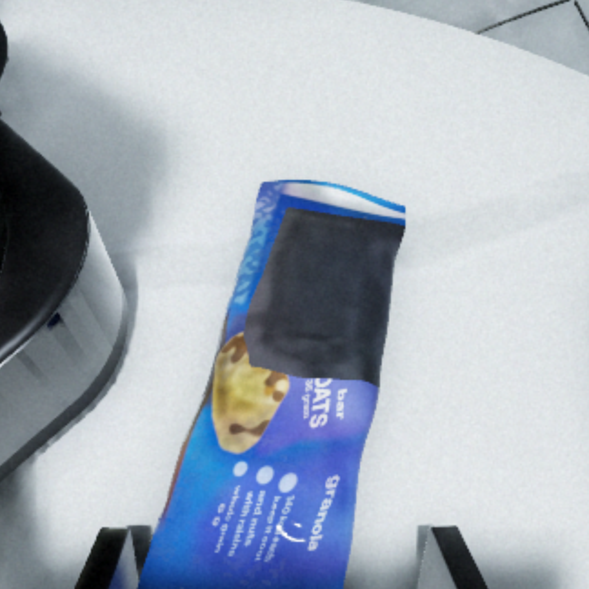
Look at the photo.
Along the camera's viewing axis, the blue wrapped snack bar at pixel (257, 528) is 124 mm out.
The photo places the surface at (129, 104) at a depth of 230 mm.
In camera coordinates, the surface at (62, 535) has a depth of 130 mm.
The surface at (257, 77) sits 240 mm from the camera.
